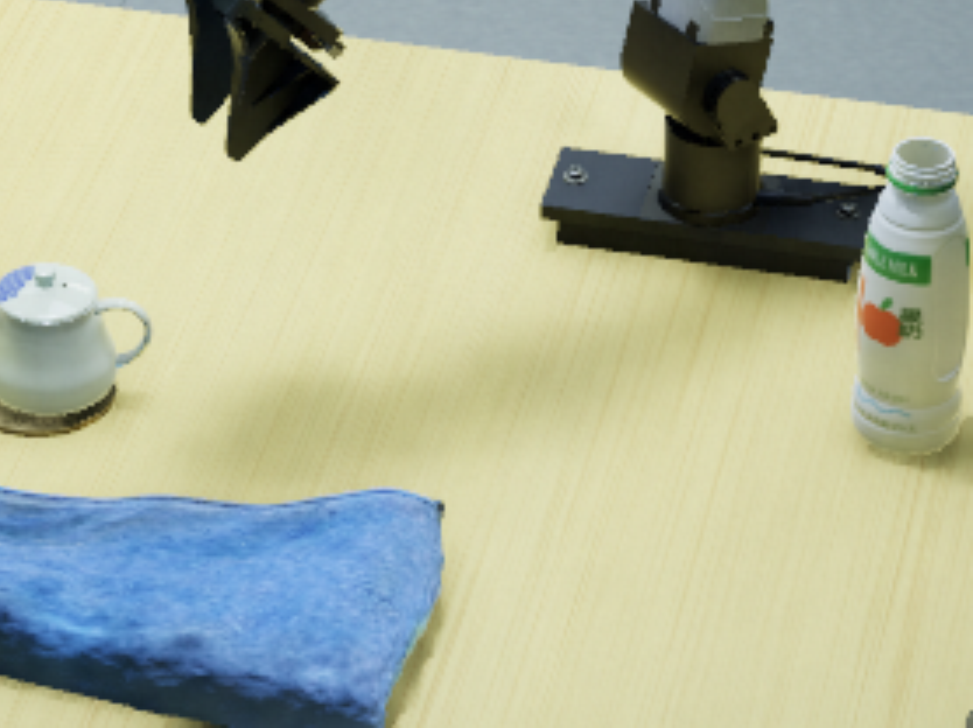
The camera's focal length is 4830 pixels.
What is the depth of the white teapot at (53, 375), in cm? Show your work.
Physical size ~ 6.0 cm
Endpoints: (53, 415), (55, 322)
Size in the image = sqrt((55 - 53)**2 + (415 - 322)**2) = 93 px
Depth = focal length * physical size / size in the image = 4830 * 6.0 / 93 = 311.6 cm
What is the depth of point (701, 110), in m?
3.034
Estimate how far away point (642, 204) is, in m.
3.115
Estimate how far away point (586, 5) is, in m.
4.841
